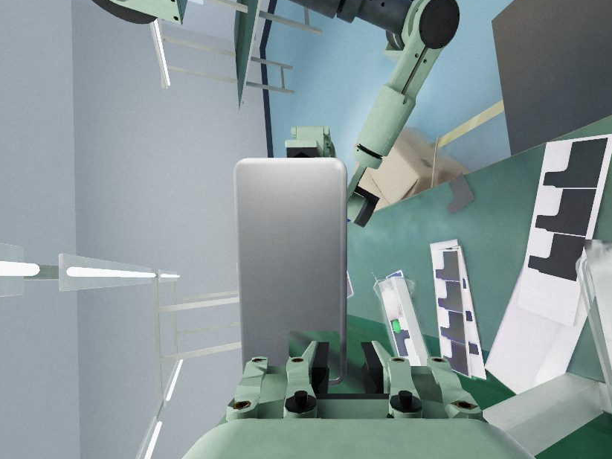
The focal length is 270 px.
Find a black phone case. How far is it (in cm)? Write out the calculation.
Pixel: (309, 199)
Edges: (237, 271), (347, 271)
Span in pixels = 347 − 237 = 110 px
Real span ≈ 8.0 cm
Depth = focal length × real span / span in pixels = 270 × 8.0 / 110 = 19.6 cm
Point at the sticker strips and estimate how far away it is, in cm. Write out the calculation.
Pixel: (447, 318)
Edges: (445, 249), (456, 371)
Span in pixels = √((456 − 445)² + (371 − 249)²) = 122 px
Real span ≈ 27.1 cm
Depth = focal length × real span / span in pixels = 270 × 27.1 / 122 = 60.0 cm
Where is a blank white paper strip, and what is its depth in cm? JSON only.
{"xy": [517, 335], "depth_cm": 47.8}
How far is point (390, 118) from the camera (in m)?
0.431
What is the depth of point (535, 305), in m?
0.445
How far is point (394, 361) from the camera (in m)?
0.132
